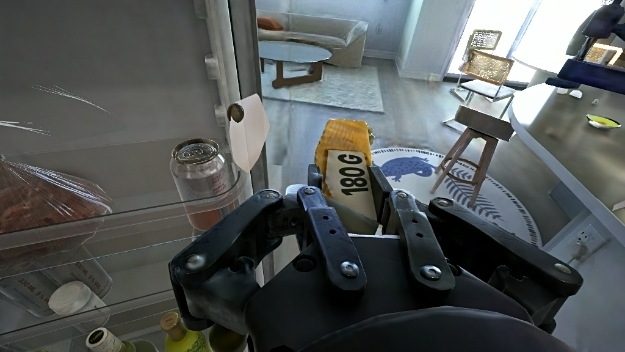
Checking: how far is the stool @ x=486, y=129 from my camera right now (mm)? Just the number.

1646

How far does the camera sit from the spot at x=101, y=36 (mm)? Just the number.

279

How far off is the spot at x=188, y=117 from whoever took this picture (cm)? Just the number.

36.3

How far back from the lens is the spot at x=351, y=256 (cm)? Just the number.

8.3

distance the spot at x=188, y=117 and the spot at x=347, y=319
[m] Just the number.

0.365

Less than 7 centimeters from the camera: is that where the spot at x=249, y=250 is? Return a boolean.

false

